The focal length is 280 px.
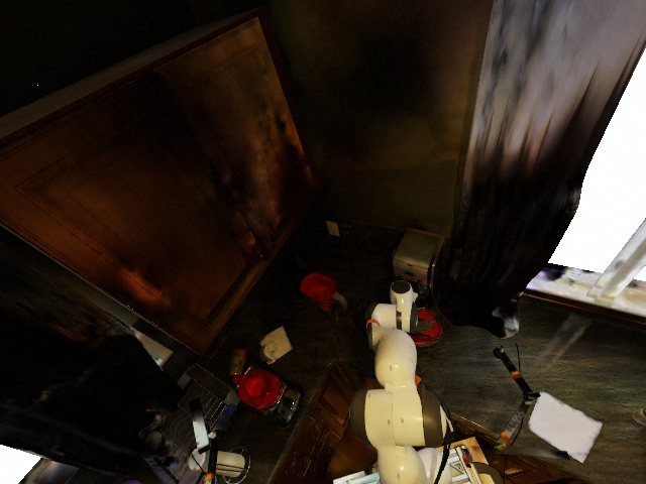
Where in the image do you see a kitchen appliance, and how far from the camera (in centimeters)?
[292,396], 118.9 centimeters

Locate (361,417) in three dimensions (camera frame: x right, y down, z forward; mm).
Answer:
(89, 403, 632)

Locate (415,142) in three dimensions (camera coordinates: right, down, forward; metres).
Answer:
(0.346, -0.373, 1.036)

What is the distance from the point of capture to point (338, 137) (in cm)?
118.7

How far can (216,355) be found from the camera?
60.30 inches

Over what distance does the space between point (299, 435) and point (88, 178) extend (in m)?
1.280

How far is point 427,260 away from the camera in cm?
117.7

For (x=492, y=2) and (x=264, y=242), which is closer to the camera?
(x=492, y=2)

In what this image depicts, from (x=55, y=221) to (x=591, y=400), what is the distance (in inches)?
67.30

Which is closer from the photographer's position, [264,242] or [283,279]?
[264,242]

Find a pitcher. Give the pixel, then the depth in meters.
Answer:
(324, 286), 1.452 meters

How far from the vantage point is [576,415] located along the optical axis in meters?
0.990

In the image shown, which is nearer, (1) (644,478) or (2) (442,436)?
(2) (442,436)

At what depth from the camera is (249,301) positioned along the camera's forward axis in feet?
5.590

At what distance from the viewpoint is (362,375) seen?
1.420 meters

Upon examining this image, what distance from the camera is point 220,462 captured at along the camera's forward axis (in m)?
1.015

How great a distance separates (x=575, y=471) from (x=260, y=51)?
1.727 metres

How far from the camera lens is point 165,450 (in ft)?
3.902

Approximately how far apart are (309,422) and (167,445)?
624 mm

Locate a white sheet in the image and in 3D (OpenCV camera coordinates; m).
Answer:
(565,422), at (0.865, 0.646, 0.985)

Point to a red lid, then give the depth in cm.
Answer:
[263, 386], 115.3 cm
